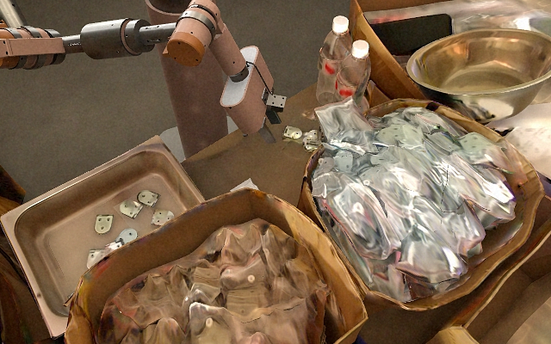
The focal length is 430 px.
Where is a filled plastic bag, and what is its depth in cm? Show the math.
Pixel: (422, 251)
Endpoints: (401, 242), (460, 272)
Apparent size = √((460 − 401)² + (272 − 242)²) = 66 px
Actual size ≈ 8.6 cm
Depth = focal length × actual size / apparent size = 430 × 8.6 / 66 = 56.0 cm
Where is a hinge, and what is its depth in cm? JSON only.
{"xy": [290, 135], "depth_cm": 97.7}
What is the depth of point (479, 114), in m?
0.715
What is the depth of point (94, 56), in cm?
72.6
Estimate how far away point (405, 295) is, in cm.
60.0
